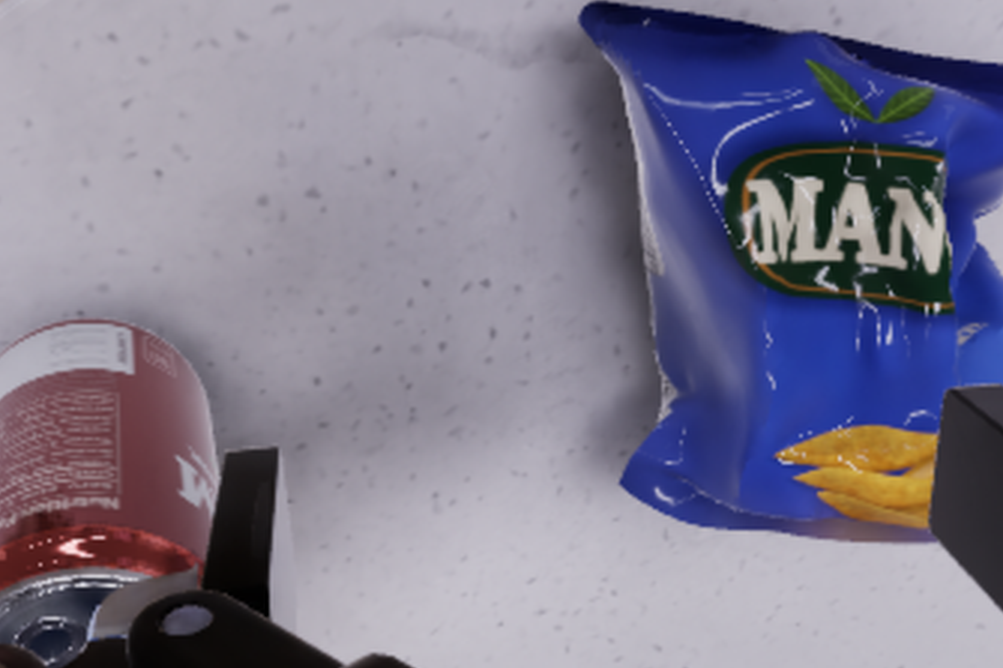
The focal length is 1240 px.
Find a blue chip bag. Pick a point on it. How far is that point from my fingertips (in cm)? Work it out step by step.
Where the fingertips would meet: at (592, 443), depth ~ 17.3 cm
Blue chip bag: at (764, 193), depth ~ 26.4 cm
Forward = object depth - fingertip depth = 26.4 - 17.3 = 9.1 cm
Right of the fingertips ~ 5.3 cm
Down from the fingertips ~ -5.3 cm
Distance = sqrt(forward**2 + right**2 + down**2) = sqrt(9.1**2 + 5.3**2 + (-5.3)**2) = 11.8 cm
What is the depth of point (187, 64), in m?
0.276
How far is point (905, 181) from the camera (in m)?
0.257
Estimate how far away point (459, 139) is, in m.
0.297
